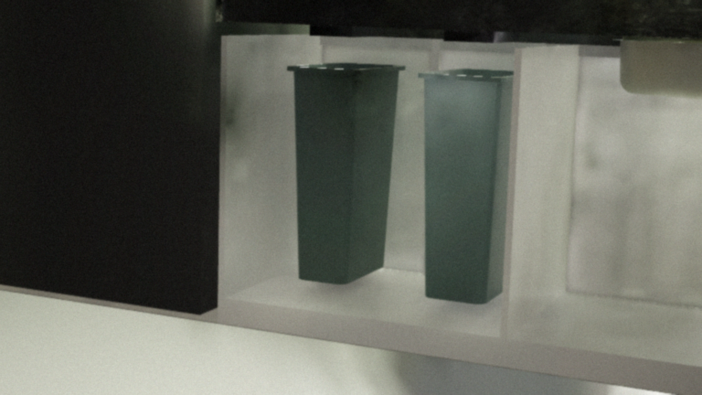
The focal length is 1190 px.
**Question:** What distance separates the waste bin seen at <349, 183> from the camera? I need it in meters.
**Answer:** approximately 3.29 metres

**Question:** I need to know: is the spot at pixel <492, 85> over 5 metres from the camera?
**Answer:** no

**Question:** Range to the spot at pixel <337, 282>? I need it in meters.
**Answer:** approximately 3.34 metres

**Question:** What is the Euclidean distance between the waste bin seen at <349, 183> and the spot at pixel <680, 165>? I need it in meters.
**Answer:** approximately 0.92 metres

